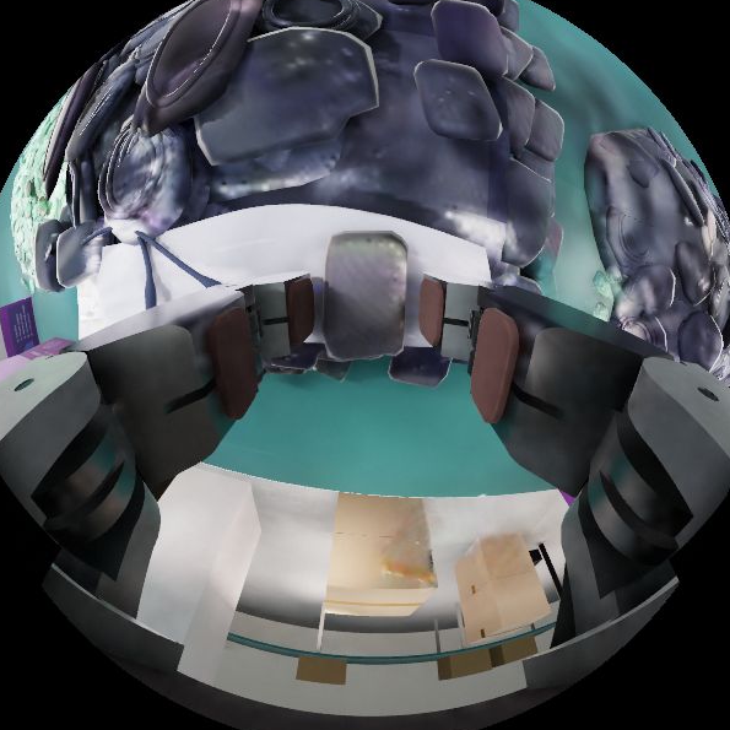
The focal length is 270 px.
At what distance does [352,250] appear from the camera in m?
0.129

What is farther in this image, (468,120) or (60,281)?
(60,281)

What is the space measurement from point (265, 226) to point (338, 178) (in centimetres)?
5.6

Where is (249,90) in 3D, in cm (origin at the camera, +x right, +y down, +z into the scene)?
(-6.2, -14.7, 8.2)

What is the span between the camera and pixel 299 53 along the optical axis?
2.86 inches

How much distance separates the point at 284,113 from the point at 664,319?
52.2cm

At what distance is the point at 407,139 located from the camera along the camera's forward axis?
0.435 feet

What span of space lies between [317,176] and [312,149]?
0.063 ft

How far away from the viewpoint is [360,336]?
5.70 inches

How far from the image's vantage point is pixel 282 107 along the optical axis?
9.3cm

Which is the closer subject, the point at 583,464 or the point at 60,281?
the point at 583,464

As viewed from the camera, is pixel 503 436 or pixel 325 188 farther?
pixel 325 188

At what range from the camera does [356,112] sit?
4.17 inches

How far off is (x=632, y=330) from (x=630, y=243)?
13.2 centimetres

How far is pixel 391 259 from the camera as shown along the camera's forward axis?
133 millimetres

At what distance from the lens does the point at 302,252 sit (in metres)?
0.148

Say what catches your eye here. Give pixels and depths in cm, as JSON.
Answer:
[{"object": "dark blue cable", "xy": [206, 281], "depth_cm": 13.2}, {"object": "purple rounded slab", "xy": [482, 74], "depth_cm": 9.4}, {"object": "rounded rectangular block", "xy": [358, 315], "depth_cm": 14.0}]

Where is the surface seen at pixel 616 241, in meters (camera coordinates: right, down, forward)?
(0.340, -0.161, 0.224)
